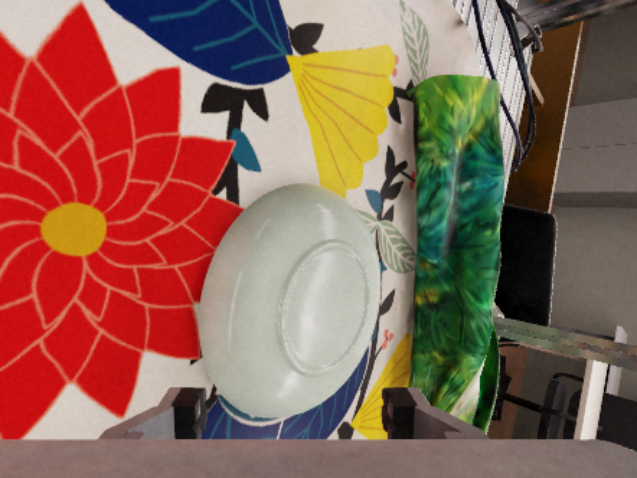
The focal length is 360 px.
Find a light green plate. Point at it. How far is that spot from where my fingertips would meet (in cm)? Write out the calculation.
Where the fingertips would meet: pixel (294, 401), depth ≈ 15.7 cm
Light green plate: pixel (313, 334), depth ≈ 27.5 cm
Ahead = object depth − fingertip depth = 27.5 − 15.7 = 11.8 cm
Right of the fingertips ≈ 1.4 cm
Down from the fingertips ≈ -0.2 cm
Total distance = √(ahead² + right² + down²) = √(11.8² + 1.4² + (-0.2)²) = 11.9 cm
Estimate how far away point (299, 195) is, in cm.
27.2
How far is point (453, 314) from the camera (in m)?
0.42
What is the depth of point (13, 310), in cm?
17.3
